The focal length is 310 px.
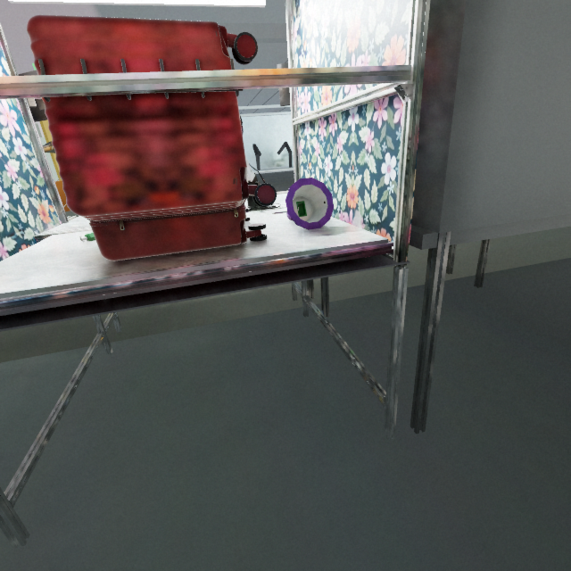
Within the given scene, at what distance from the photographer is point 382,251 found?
0.874m

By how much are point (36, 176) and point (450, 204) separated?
1.659 meters

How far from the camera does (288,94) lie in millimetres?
1725

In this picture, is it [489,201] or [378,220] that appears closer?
[489,201]

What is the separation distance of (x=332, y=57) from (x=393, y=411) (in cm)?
132.2

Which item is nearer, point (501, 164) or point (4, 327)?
point (4, 327)

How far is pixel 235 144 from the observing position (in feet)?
2.384

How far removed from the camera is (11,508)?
0.892 meters

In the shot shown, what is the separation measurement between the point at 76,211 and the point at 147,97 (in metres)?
0.284

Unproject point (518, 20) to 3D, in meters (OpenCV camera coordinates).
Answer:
(0.540, -0.615, 0.729)

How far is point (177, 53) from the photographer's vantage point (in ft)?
2.204

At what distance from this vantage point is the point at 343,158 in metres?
1.227

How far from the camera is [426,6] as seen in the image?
0.673 metres

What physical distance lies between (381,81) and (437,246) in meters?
0.462

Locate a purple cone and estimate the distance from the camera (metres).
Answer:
(307, 194), 1.104 metres

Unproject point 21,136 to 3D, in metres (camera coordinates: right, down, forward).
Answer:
(-1.110, -0.626, 1.325)

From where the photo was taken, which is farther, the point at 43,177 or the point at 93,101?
the point at 43,177

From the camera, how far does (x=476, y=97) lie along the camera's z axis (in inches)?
30.33
